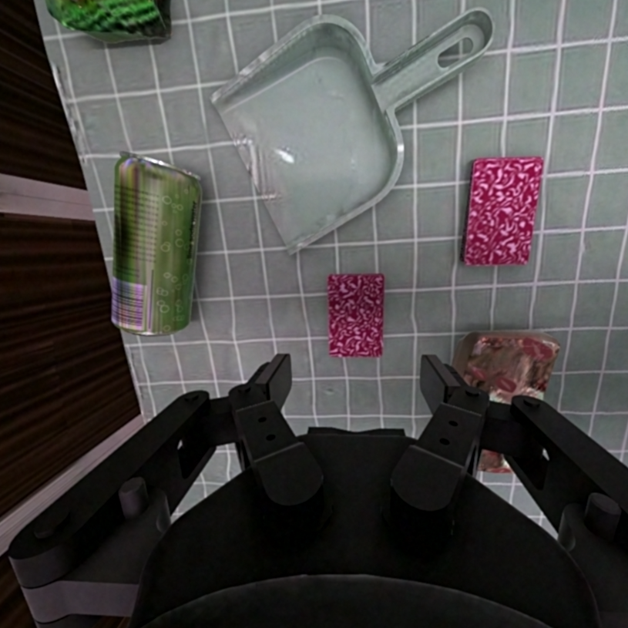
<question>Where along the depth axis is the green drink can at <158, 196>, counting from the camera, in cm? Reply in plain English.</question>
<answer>The green drink can at <158, 196> lies at roughly 21 cm from the camera.</answer>
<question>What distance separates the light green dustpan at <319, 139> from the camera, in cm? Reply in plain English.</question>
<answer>The light green dustpan at <319, 139> lies at roughly 23 cm from the camera.</answer>
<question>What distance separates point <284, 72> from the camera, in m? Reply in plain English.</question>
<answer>Point <284, 72> has a depth from the camera of 0.22 m.</answer>
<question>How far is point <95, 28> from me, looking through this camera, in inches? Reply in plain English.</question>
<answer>Point <95, 28> has a depth from the camera of 9 in.</answer>
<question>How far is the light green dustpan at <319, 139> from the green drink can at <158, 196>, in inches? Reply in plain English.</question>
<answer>Taking depth into account, the light green dustpan at <319, 139> and the green drink can at <158, 196> are 6 in apart.</answer>
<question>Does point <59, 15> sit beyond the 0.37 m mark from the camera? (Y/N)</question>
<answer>N.</answer>
